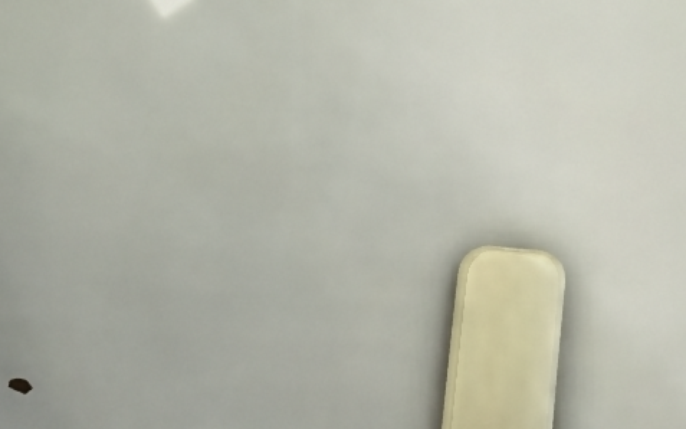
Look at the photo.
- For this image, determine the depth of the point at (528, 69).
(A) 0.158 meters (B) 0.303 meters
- (A) 0.158 meters
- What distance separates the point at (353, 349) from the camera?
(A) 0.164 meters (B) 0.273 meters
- (A) 0.164 meters
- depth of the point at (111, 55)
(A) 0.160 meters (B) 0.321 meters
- (A) 0.160 meters
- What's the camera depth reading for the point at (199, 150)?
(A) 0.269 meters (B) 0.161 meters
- (B) 0.161 meters
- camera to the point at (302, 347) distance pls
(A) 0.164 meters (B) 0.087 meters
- (A) 0.164 meters
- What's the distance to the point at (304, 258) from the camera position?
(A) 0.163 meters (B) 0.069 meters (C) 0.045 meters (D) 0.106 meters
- (A) 0.163 meters
